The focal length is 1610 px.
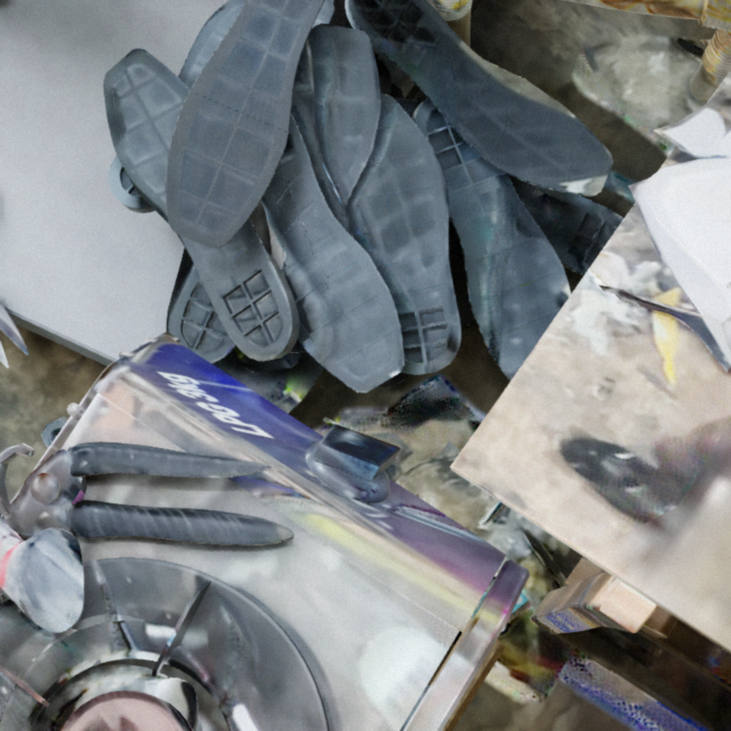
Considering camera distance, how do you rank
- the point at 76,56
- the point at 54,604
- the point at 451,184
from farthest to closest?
the point at 76,56 > the point at 451,184 > the point at 54,604

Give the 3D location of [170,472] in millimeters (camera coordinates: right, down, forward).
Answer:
(-124, 68, 1025)

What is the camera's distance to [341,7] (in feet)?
4.861

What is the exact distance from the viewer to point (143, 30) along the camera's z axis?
1.556 metres

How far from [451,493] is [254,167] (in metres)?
0.382

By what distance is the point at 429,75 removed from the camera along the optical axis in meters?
1.436

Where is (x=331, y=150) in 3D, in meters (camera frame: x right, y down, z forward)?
(-0.029, -0.183, 1.373)

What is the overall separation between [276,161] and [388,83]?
22.4 cm

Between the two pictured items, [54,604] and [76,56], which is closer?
[54,604]

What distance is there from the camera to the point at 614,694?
1471mm

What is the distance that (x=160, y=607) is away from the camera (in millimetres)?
1030

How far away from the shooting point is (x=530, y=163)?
1.455 metres

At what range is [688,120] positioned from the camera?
109.9 centimetres

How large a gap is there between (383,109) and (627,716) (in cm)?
59.0

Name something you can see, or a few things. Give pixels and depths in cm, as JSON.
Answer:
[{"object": "grey rubber sole", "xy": [245, 113], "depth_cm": 131.8}, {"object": "shoe sole", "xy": [260, 288], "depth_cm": 135.9}, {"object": "pliers", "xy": [50, 503], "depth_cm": 102.8}]

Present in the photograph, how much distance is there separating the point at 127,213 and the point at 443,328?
333 millimetres

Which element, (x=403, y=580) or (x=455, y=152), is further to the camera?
(x=455, y=152)

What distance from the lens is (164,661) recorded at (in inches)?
39.50
